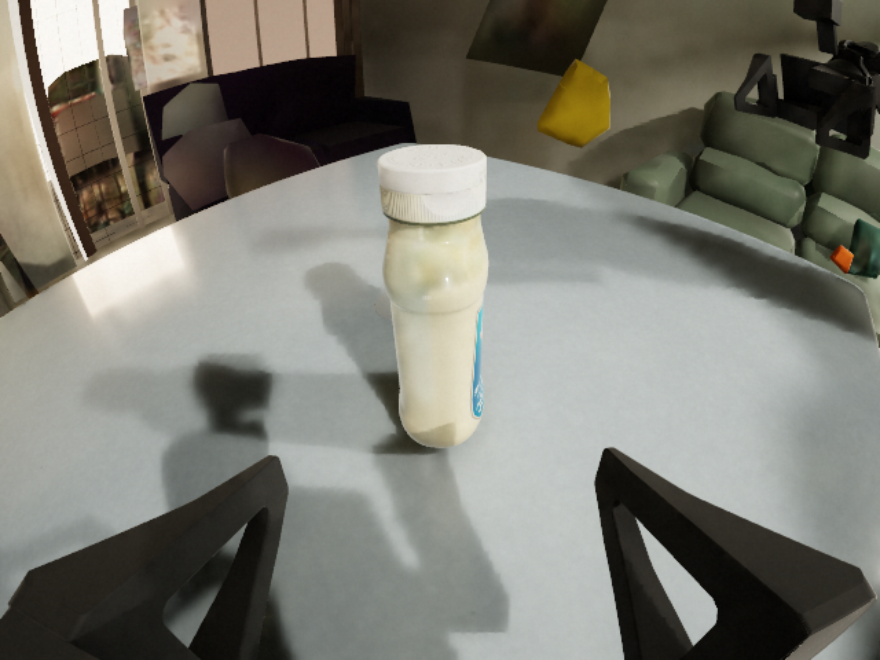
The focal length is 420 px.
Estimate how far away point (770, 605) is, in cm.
3.7
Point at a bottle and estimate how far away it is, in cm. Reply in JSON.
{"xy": [431, 296], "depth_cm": 15.0}
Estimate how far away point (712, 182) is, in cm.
152.5
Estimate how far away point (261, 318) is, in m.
0.306
